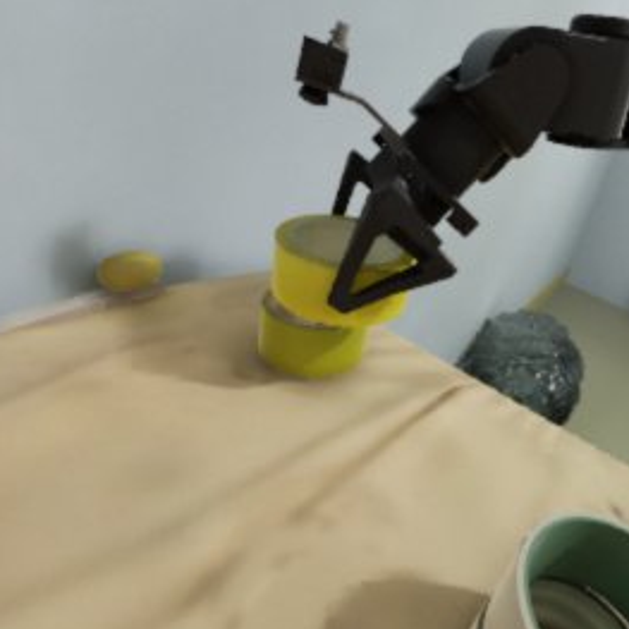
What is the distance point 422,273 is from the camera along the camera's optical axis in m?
0.263

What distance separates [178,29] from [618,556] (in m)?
0.463

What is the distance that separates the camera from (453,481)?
29.3 centimetres

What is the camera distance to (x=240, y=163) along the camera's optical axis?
49.1 cm

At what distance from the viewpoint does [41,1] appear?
33.7 cm

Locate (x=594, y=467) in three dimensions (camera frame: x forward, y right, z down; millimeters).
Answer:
(317, 228, 122)

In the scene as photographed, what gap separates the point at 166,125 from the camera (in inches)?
16.75

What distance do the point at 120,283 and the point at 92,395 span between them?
0.117 metres

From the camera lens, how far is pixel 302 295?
0.986 feet

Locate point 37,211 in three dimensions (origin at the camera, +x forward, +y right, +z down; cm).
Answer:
(40.0, -18.1, -7.8)

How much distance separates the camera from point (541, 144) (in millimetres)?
1084

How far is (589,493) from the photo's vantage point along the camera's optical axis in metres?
0.293

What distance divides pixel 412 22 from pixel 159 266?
1.414 ft

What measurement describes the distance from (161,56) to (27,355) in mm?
244
